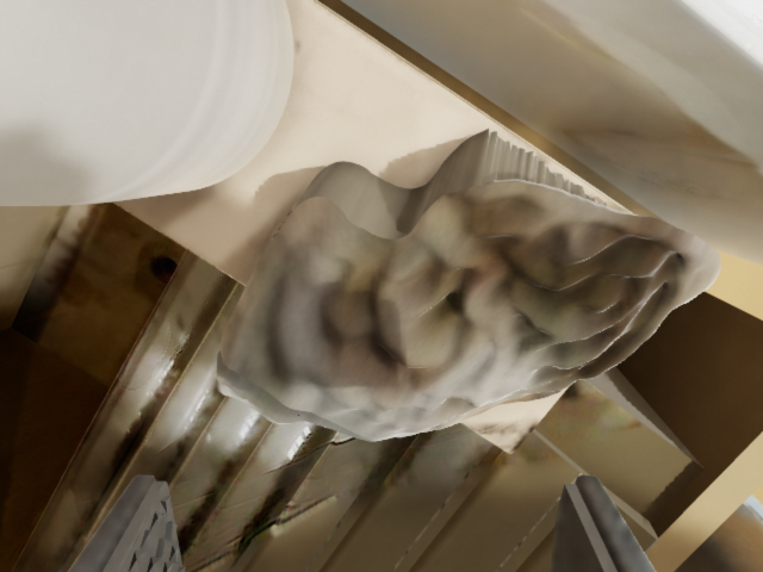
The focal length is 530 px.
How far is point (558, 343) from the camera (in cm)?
16.6
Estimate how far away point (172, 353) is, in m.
0.339
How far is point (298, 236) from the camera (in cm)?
15.8
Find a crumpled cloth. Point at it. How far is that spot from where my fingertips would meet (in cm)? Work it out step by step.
Where the fingertips would meet: at (366, 530), depth ≈ 10.0 cm
Crumpled cloth: at (471, 311), depth ≈ 15.7 cm
Ahead = object depth − fingertip depth = 15.7 − 10.0 = 5.7 cm
Right of the fingertips ≈ 3.0 cm
Down from the fingertips ≈ -3.9 cm
Total distance = √(ahead² + right² + down²) = √(5.7² + 3.0² + (-3.9)²) = 7.5 cm
